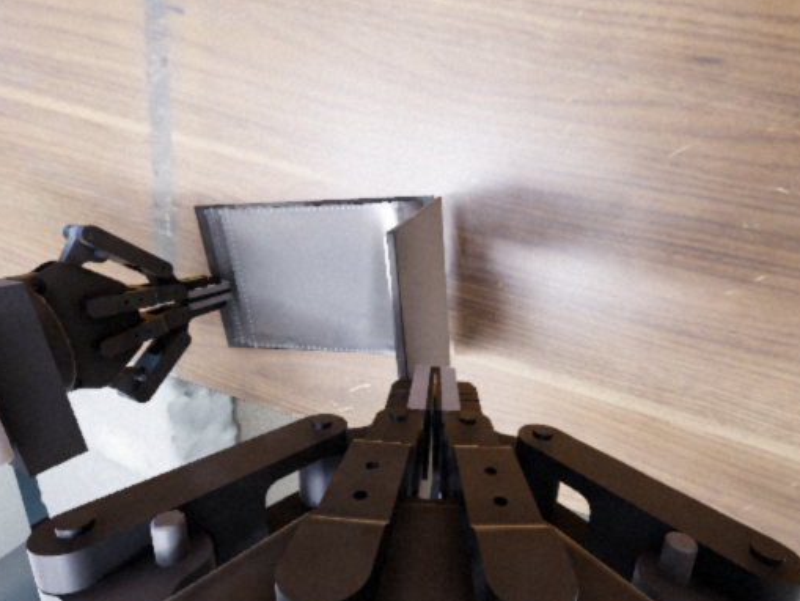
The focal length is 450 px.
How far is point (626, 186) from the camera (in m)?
0.289
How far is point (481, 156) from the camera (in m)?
0.302
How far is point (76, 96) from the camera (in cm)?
35.5
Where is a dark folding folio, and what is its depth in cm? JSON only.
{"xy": [307, 302], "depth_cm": 35.6}
